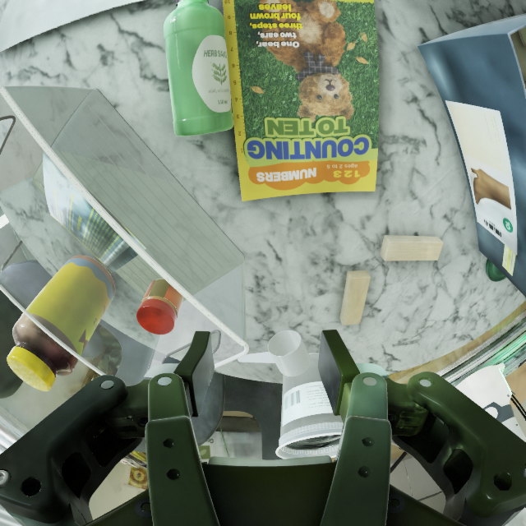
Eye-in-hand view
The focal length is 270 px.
Operator: L/R offset to the wooden block near 357,298 from the tips?
Robot: right by 111mm
Operator: Please say if the jar near 53,353 is on the left or right of the tool.
Robot: left
Operator: Which way should the end effector shift to line up with the plastic scoop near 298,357, left or right?
Robot: right
Operator: quick check: the green bottle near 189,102 left or right of the tool tip
Robot: left
Operator: You're looking through the wrist camera. How would you move to aim straight at the spot at 327,400?
Robot: right by 80mm, down by 169mm
Operator: By how much should the gripper move forward to bring its tips level with the plastic scoop?
Robot: 179mm
